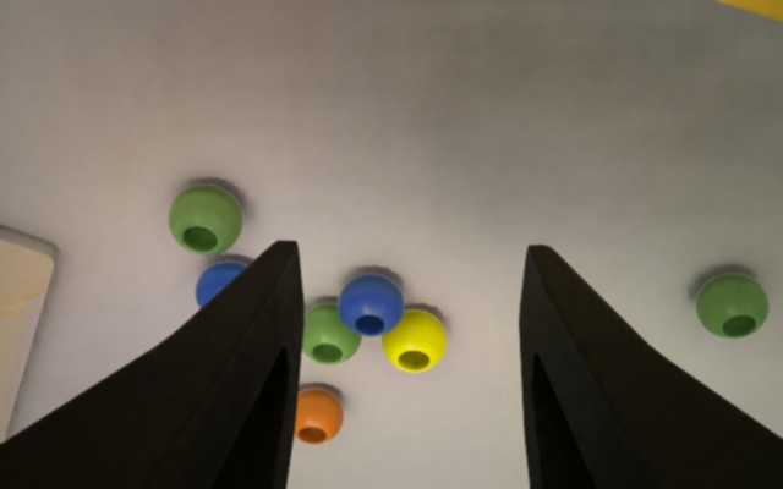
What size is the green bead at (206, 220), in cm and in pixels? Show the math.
Actual size ≈ 1.9 cm
Edge pixels: (168, 220), (243, 220)
Size in pixels = 243 − 168 = 75 px
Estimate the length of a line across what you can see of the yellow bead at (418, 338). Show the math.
Actual size ≈ 1.8 cm
Edge pixels: (395, 365), (437, 318)
Size in pixels = √((437 − 395)² + (365 − 318)²) = 63 px
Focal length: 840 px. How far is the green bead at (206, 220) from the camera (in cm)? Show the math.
Distance from the camera = focal length × actual size ÷ size in pixels = 840 × 1.9 ÷ 75 = 21.3 cm
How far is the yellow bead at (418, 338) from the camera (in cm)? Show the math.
Distance from the camera = focal length × actual size ÷ size in pixels = 840 × 1.8 ÷ 63 = 24.0 cm
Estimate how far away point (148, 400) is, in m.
0.07
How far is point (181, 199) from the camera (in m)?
0.21
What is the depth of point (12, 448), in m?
0.06
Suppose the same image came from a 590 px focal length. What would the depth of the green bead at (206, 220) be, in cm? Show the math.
Distance from the camera = focal length × actual size ÷ size in pixels = 590 × 1.9 ÷ 75 = 14.9 cm
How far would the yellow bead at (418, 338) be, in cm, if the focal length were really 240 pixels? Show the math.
Distance from the camera = focal length × actual size ÷ size in pixels = 240 × 1.8 ÷ 63 = 6.9 cm
